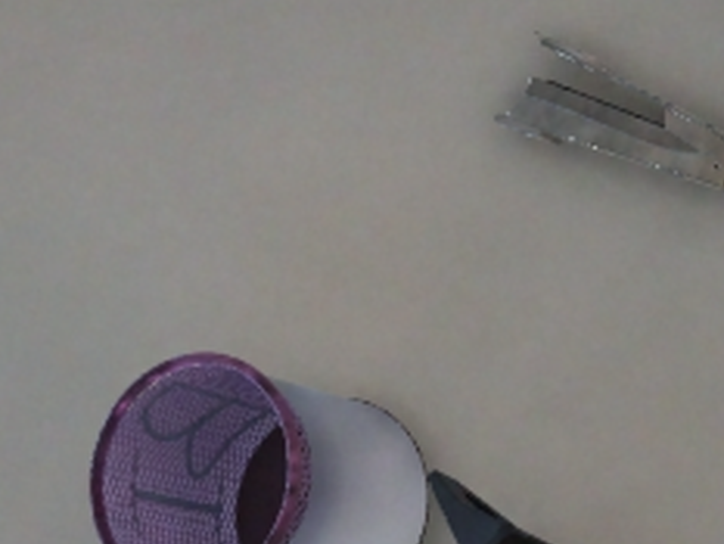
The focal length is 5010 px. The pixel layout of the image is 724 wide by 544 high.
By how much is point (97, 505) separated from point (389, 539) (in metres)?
0.110

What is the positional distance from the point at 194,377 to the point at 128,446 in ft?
0.119

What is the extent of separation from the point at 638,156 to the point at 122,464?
0.222 metres

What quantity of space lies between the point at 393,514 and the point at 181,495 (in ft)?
0.279

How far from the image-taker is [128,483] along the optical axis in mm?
1857

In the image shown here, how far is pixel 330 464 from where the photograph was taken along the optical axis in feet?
5.979

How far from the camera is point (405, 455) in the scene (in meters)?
1.872

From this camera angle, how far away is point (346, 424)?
1846 millimetres

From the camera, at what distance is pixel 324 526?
1822 millimetres

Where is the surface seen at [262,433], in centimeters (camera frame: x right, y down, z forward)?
(-3.8, 6.2, 191.5)

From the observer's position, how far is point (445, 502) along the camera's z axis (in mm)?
1795

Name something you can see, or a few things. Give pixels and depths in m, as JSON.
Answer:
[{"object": "gray stapler", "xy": [697, 163], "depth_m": 1.826}, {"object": "purple mesh bin", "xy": [321, 498], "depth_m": 1.816}]

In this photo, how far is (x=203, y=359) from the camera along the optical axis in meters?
1.825

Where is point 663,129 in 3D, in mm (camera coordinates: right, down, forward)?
(111, -52, 1838)

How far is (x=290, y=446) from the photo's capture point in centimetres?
179.9
